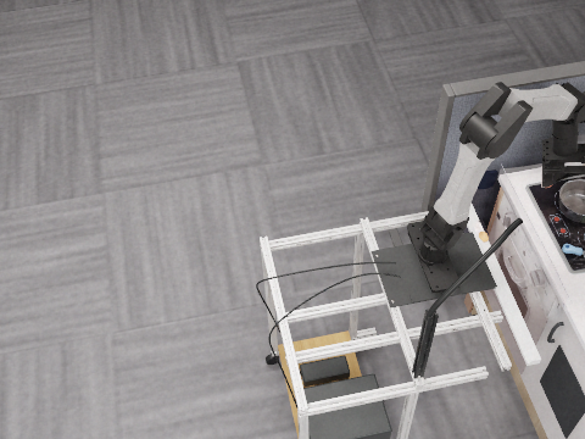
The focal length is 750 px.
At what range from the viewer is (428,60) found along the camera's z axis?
319.4 cm

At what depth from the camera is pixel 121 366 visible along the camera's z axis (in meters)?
2.344

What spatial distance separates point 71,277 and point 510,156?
4.908 ft

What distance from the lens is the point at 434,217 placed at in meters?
1.674

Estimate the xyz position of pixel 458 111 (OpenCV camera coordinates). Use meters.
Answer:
(0.411, -0.267, 1.843)

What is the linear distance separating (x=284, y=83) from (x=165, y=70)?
0.523 metres

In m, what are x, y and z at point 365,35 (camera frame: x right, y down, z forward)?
(0.322, -0.813, 3.305)

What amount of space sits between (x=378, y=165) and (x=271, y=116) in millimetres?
496

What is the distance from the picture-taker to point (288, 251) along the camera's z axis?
2.597m

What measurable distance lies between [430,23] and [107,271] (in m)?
1.817

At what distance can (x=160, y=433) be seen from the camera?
2206 millimetres

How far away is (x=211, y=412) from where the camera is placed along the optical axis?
2241mm

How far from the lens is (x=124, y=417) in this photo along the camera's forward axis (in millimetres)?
2239

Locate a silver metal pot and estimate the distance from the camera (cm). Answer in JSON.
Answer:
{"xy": [583, 192], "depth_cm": 188.3}

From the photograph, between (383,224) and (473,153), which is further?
(383,224)

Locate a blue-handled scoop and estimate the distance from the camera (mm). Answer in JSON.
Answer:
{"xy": [567, 249], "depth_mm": 1768}

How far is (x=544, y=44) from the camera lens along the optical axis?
10.621ft

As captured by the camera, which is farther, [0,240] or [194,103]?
[194,103]

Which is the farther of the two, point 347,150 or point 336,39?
point 336,39
